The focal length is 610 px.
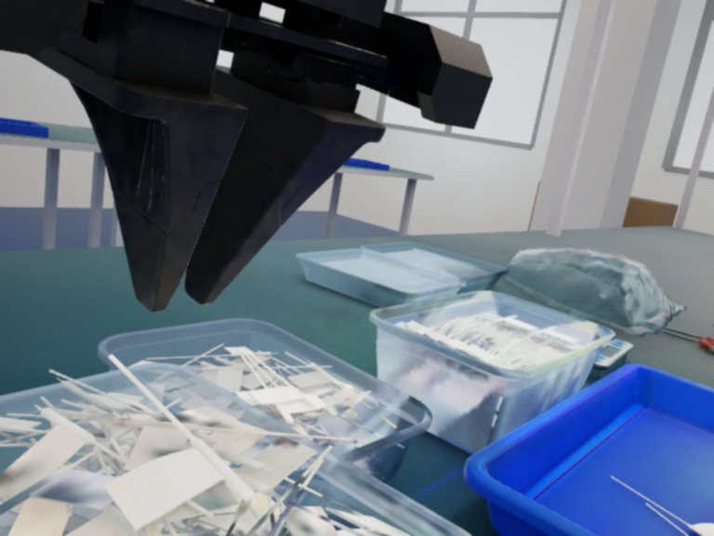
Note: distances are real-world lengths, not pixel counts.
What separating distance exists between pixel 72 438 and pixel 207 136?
116 millimetres

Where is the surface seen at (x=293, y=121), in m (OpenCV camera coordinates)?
(-0.018, -0.041, 0.169)

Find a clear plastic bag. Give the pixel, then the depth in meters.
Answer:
[610, 279], 0.692 meters

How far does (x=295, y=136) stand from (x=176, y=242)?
0.044 meters

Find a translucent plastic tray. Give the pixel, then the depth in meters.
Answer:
[397,282], 0.717 meters

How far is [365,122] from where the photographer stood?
0.179 m

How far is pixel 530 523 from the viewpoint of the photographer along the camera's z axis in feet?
0.909

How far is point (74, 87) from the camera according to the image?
156mm

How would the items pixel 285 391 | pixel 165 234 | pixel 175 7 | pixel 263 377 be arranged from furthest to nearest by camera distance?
pixel 263 377
pixel 285 391
pixel 165 234
pixel 175 7

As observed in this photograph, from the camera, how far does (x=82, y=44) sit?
0.428 ft

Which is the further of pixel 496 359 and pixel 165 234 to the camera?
pixel 496 359

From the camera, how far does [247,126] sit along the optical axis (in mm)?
180

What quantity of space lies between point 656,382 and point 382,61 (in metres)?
0.436

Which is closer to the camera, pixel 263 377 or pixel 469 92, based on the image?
pixel 469 92

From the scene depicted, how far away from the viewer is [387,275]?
74.2 cm

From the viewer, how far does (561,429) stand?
38.5 centimetres

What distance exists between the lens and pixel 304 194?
17.9 cm

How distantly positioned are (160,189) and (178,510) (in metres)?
0.094

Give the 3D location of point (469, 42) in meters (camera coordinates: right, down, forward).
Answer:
(0.038, -0.076, 0.204)
